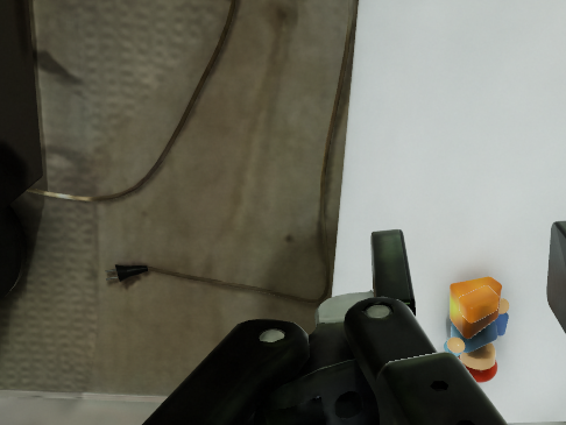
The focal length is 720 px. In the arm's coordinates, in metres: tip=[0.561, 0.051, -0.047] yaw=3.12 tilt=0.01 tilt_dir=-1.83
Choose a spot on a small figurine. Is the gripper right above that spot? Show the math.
Small figurine: at (469, 328)
Going straight down, the gripper lands at: (440, 191)
Error right in the image ≈ 0.007 m
Error up in the image ≈ -0.041 m
Image right, in the arm's axes = (cos(yaw), sin(yaw)) = (cos(3.12), sin(3.12)) = (-1.000, 0.022)
Image up, in the arm's axes = (-sin(yaw), cos(yaw)) = (-0.022, -1.000)
Move = error right × image right + error up × image up = 0.007 × (-1.000, 0.022) + (-0.041) × (-0.022, -1.000) = (-0.006, 0.041) m
Goal = tip + move = (0.561, 0.051) + (-0.006, 0.041) = (0.555, 0.092) m
Distance to move = √((-0.006)² + 0.041²) = 0.041 m
Lined up (within 0.02 m)? 0.041 ≥ 0.02, so no
